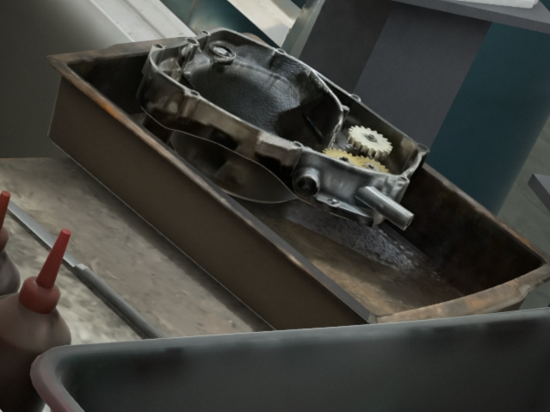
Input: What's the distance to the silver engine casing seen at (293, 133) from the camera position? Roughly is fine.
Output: 2.1 meters
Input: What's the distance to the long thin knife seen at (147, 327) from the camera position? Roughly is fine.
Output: 1.8 meters
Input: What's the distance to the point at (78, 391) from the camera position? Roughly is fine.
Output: 1.4 meters
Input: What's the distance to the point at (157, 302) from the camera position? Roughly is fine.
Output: 1.8 meters
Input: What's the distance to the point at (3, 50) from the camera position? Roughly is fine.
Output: 2.4 meters
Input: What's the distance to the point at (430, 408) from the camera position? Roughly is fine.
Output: 1.7 meters
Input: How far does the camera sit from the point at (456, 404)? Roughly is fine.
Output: 1.7 meters
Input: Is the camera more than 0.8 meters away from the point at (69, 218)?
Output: yes
